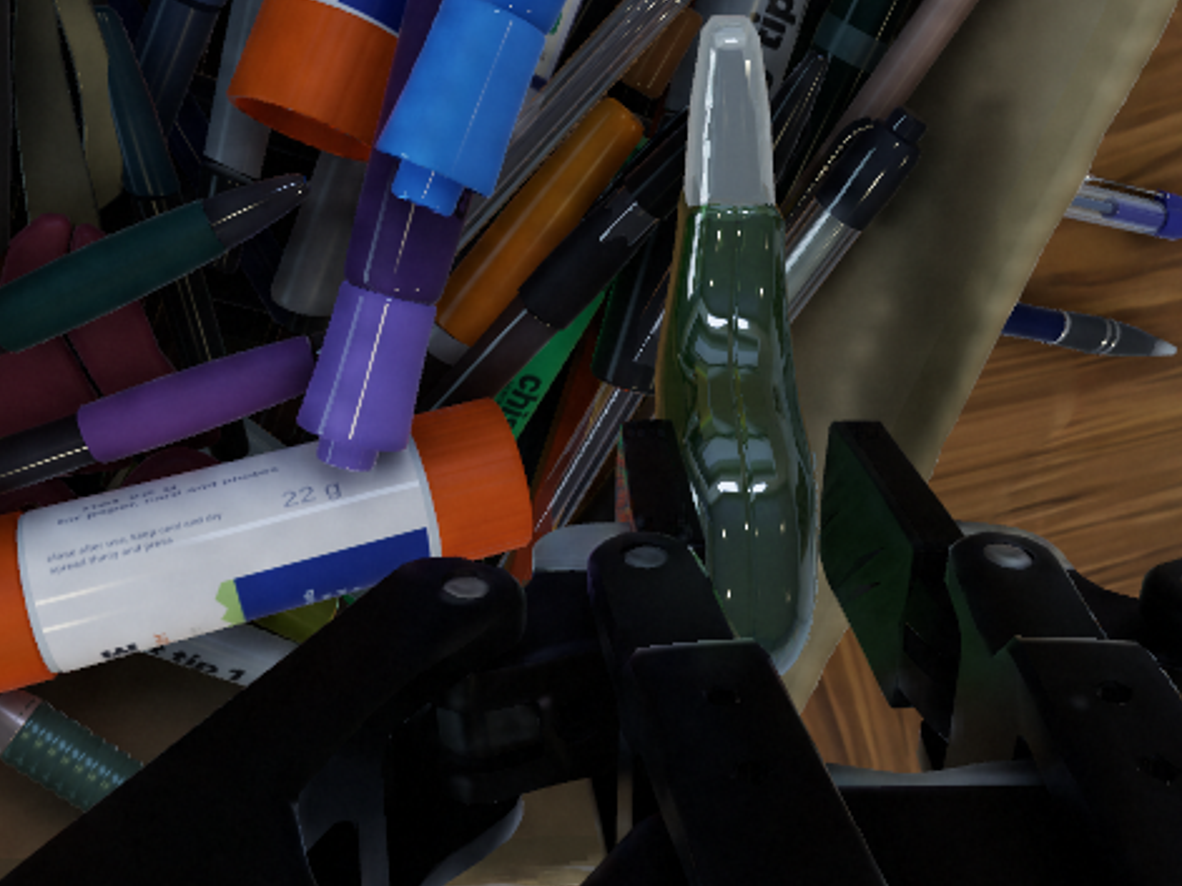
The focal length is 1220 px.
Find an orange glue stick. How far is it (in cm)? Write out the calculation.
Location: (146, 545)
Edges: (25, 596), (524, 472)
Apparent size = √((524 − 25)² + (596 − 472)²) = 514 px
Actual size ≈ 7.7 cm
Depth = focal length × actual size / apparent size = 1220 × 7.7 / 514 = 18.3 cm
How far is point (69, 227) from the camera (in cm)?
18.7
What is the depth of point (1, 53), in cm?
17.0
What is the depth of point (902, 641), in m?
0.136
